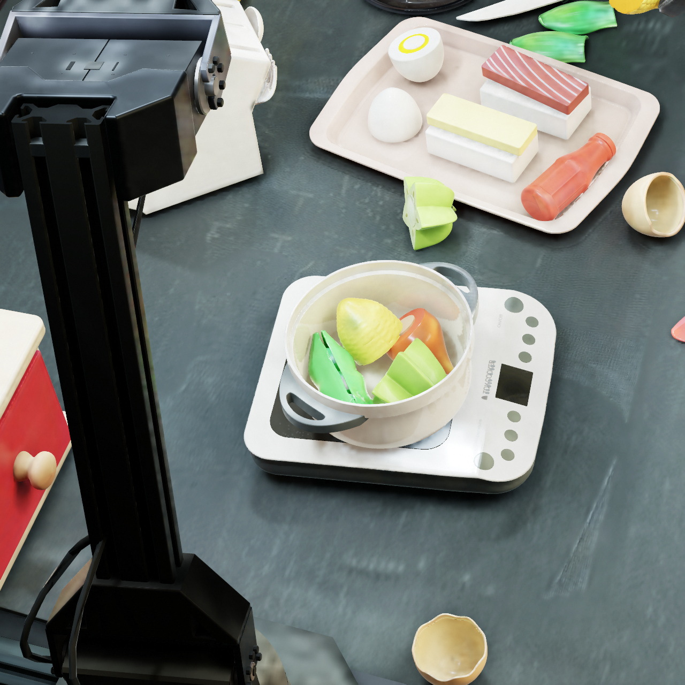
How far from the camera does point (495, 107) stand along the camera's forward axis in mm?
1477

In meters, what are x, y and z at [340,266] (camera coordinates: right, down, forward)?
(-0.002, -0.052, 1.414)

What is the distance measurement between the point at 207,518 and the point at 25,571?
0.117 metres

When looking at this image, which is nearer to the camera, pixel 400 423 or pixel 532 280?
pixel 400 423

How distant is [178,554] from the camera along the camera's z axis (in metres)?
1.016

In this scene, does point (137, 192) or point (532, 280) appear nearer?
point (137, 192)

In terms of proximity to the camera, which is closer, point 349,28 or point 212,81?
point 212,81

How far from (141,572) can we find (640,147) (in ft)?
1.901

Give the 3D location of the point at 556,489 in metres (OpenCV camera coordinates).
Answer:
(0.132, 0.091, 1.274)

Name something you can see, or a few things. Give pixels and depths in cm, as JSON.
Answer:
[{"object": "white egg", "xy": [396, 123], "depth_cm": 146.7}, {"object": "toy omelette slice", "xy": [466, 124], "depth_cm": 143.6}, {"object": "brown egg shell", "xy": [452, 645], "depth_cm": 120.4}]

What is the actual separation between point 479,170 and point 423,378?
0.827 feet

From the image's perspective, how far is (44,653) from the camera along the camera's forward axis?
124.6 cm

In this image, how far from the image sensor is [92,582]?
1015 millimetres

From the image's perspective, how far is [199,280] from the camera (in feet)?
4.665

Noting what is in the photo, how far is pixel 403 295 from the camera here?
1.305 meters

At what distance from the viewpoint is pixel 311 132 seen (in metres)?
1.483

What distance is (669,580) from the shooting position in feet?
4.014

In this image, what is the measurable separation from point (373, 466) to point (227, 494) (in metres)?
0.103
